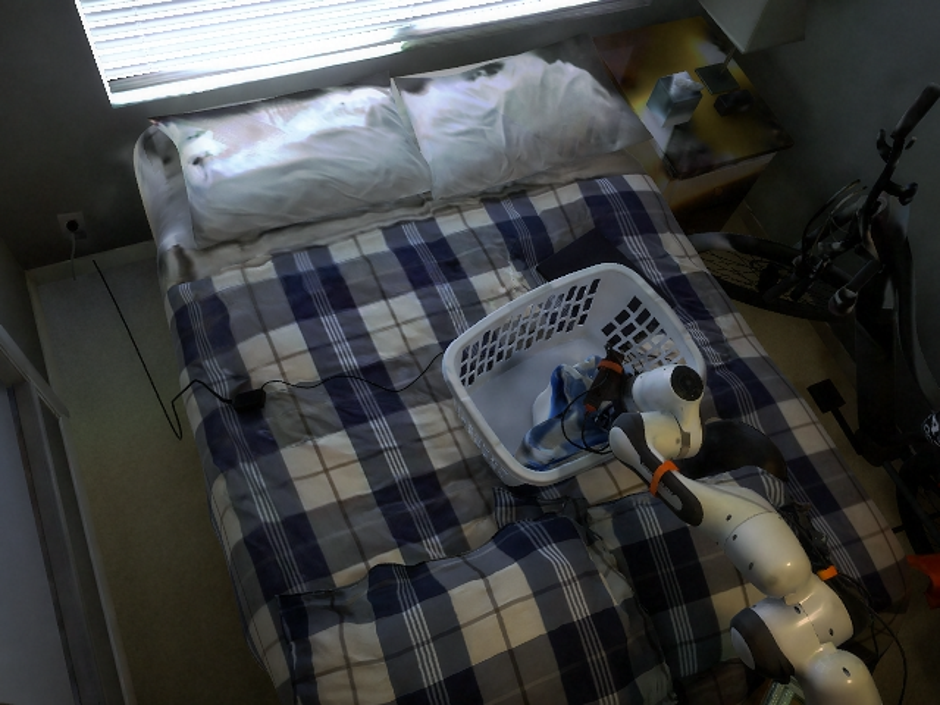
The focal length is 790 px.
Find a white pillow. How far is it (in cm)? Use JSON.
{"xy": [329, 137], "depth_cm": 222.7}
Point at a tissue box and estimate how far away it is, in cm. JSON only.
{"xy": [669, 107], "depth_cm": 249.7}
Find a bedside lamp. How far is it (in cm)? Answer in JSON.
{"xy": [774, 27], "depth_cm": 238.2}
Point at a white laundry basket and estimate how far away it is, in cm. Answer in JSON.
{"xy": [488, 419], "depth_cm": 200.5}
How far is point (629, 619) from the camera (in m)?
1.623
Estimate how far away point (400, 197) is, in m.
2.247
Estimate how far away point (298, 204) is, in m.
2.124
